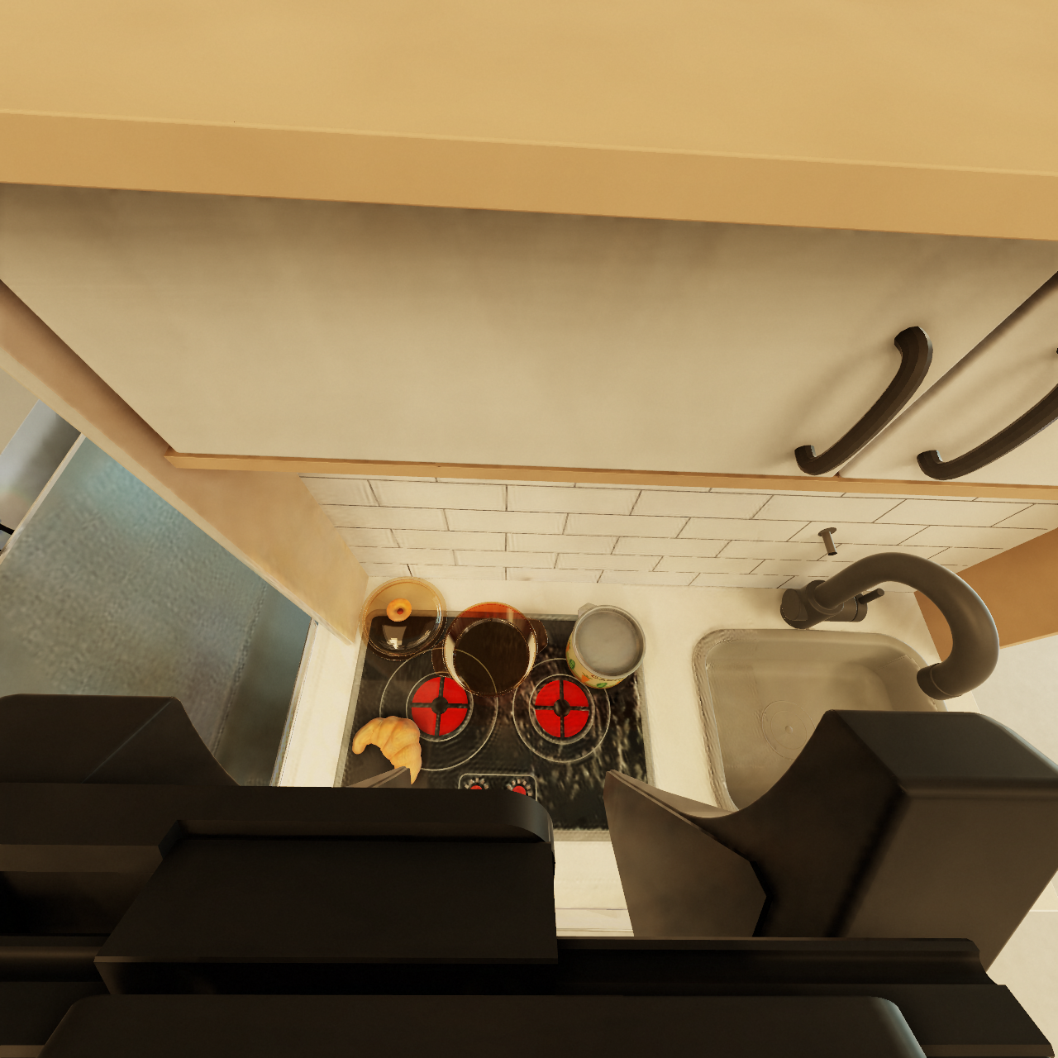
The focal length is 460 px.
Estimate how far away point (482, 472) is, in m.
0.209
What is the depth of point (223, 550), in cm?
54.3
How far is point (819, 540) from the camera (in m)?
0.402
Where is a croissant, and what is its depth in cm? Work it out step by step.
Pixel: (396, 745)
Edge pixels: (363, 726), (420, 756)
Size in the image = √((420 − 363)² + (756 − 726)²) = 64 px
Actual size ≈ 5.6 cm
Distance from the camera = focal length × actual size ÷ size in the image = 460 × 5.6 ÷ 64 = 40.2 cm
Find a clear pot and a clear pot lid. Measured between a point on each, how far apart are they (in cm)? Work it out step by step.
Clear pot: pixel (492, 660), depth ≈ 44.6 cm
Clear pot lid: pixel (402, 625), depth ≈ 44.4 cm
Difference in the image plane ≈ 9.4 cm
Depth difference = 44.6 − 44.4 = 0.2 cm
Total distance = √(difference in the image plane² + depth difference²) = √(9.4² + 0.2²) = 9.4 cm
